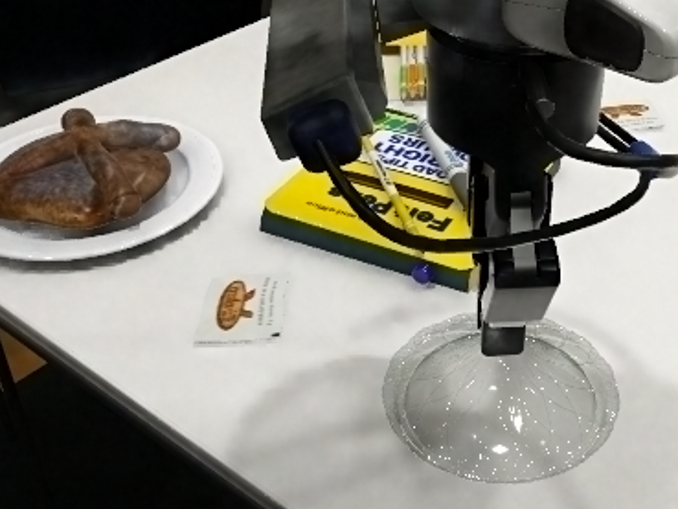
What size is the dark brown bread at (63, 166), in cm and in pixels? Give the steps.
Physical span ≈ 11.9 cm
Opposite edges: (3, 158), (167, 182)
Span in pixels = √((167 - 3)² + (182 - 158)²) = 166 px
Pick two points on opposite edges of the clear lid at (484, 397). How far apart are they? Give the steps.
Physical span ≈ 12.5 cm
Opposite edges: (382, 390), (618, 408)
Span in pixels = √((618 - 382)² + (408 - 390)²) = 237 px
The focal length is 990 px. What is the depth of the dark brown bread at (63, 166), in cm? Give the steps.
Distance from the camera = focal length · physical span / span in pixels = 990 · 11.9 / 166 = 71.0 cm
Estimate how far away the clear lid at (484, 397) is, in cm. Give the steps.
Distance from the camera = focal length · physical span / span in pixels = 990 · 12.5 / 237 = 52.2 cm
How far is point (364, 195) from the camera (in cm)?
68.8
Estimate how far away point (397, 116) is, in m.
0.782
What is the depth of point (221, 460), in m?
0.517
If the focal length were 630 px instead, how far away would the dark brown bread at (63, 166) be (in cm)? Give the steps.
Distance from the camera = focal length · physical span / span in pixels = 630 · 11.9 / 166 = 45.2 cm
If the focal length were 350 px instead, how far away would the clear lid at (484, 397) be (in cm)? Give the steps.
Distance from the camera = focal length · physical span / span in pixels = 350 · 12.5 / 237 = 18.5 cm
